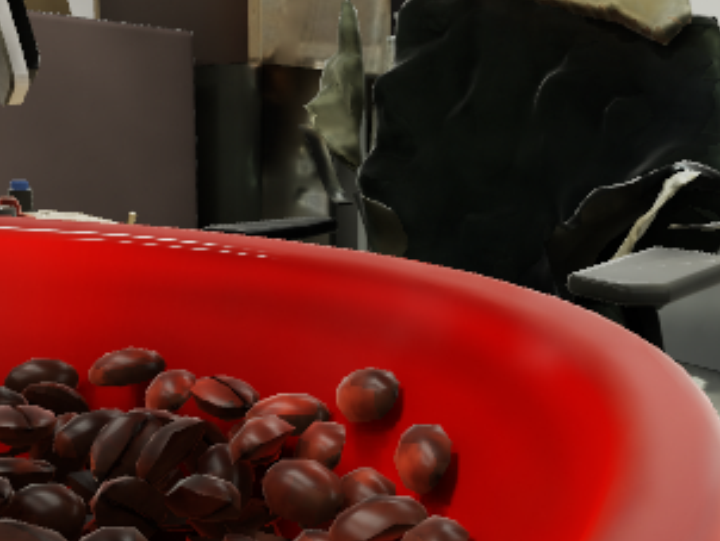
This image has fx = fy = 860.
Q1. I need to know: is the spot at pixel (137, 34) nearer the camera than the office chair at (632, 275) is? True or false?
A1. False

Q2. Would you say the spot at pixel (568, 89) lies more than 3 m from where the camera is? True or false?
A2. False

Q3. What's the distance from my viewpoint to the spot at pixel (396, 511) in m? A rough figure will do. Leave out the unit.
A3. 0.09

Q4. please estimate depth for the spot at pixel (320, 106)
(in m) A rough figure will do. Leave out the unit.
A4. 1.37

Q5. Which of the spot at pixel (437, 260) or the spot at pixel (535, 370) is the shorter distance from the camera?
A5. spot at pixel (535, 370)

